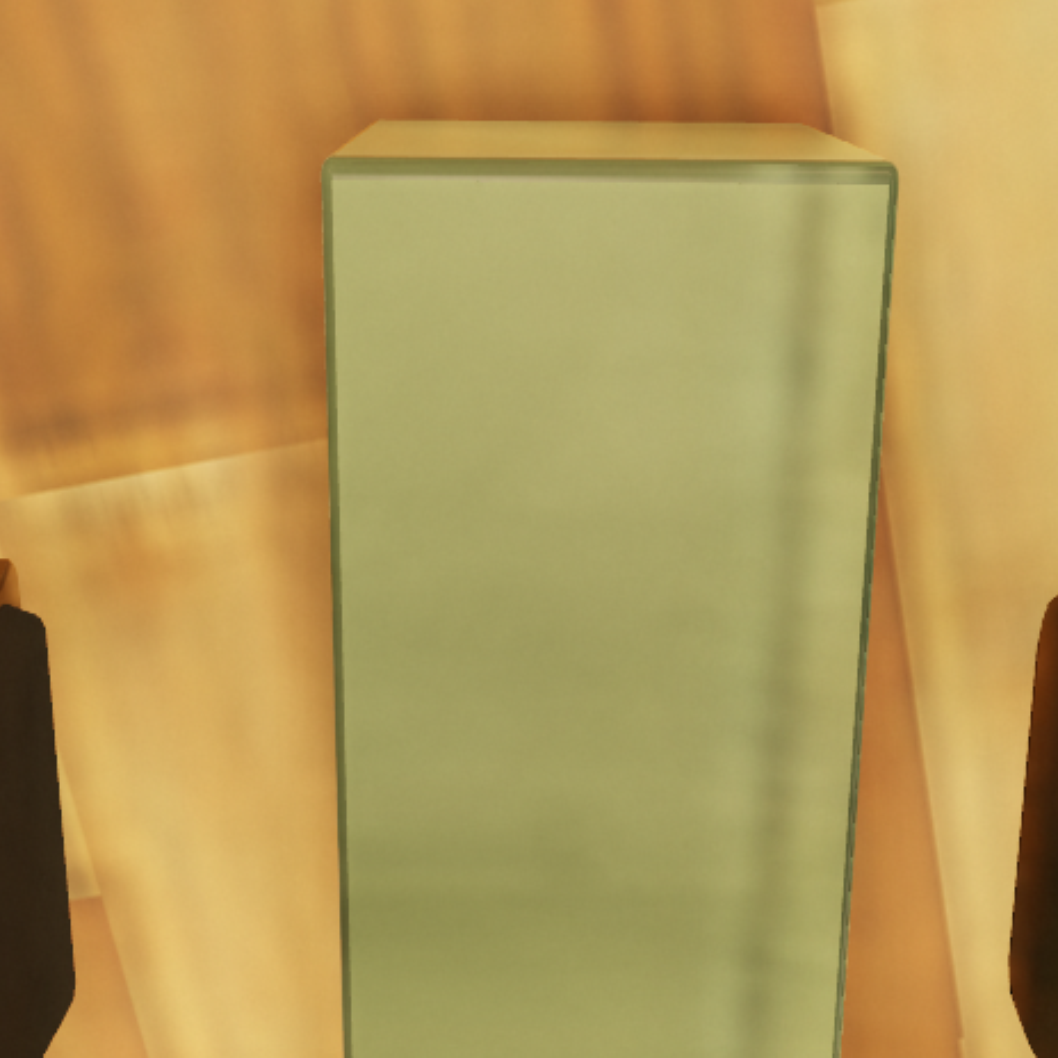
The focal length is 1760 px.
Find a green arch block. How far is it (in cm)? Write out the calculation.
Location: (639, 837)
Edge pixels: (330, 589), (872, 589)
Apparent size = 872 − 330 = 542 px
Real size ≈ 2.8 cm
Depth = focal length × real size ÷ apparent size = 1760 × 2.8 ÷ 542 = 9.1 cm
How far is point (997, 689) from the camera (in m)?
0.124
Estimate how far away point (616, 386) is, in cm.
8.9
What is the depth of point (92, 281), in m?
0.118
